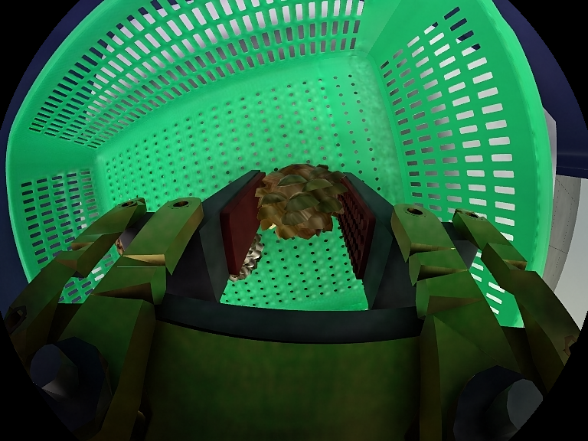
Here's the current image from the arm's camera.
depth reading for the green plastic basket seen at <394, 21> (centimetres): 8
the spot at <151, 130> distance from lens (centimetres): 14
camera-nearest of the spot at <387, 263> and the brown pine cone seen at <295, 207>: spot at <387, 263>
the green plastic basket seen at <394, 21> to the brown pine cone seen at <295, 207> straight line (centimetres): 13
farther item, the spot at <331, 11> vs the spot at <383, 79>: spot at <383, 79>
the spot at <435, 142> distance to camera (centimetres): 10
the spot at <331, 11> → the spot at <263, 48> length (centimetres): 5
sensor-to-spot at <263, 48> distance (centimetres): 10
